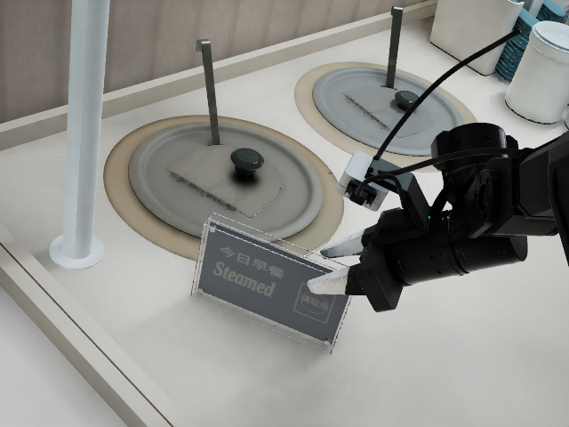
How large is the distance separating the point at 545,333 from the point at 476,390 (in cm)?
14.4

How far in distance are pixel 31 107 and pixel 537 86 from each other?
0.783 meters

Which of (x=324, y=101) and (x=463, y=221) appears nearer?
(x=463, y=221)

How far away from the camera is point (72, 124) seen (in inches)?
28.14

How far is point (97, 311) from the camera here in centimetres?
77.3

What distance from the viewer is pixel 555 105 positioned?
1.253 metres

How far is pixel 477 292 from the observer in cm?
91.4

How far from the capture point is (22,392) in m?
0.685

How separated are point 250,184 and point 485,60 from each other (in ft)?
1.975

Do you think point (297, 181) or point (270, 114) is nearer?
point (297, 181)

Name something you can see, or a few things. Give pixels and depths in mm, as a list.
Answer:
- steel ladle handle (208, 74): 1007 mm
- sign (230, 247): 755 mm
- white jar (553, 87): 1231 mm

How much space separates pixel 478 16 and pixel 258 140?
531 mm

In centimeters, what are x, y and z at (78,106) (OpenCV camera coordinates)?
(-18.7, -9.8, 70.0)

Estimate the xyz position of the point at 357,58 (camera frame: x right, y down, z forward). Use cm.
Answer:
(12.7, -26.9, 132.3)

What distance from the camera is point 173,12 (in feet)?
3.447

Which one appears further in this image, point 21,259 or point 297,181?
point 297,181

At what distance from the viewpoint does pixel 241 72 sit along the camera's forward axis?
3.903ft

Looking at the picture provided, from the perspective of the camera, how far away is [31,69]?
93.4 cm
